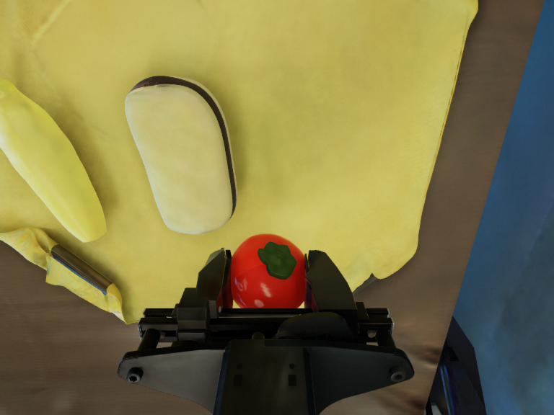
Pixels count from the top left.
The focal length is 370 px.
Operator: Tell me the end-effector-frame translation to the yellow toy banana. [inches]
Robot: Left: 5.0 in, up: 1.7 in, forward: 1.5 in
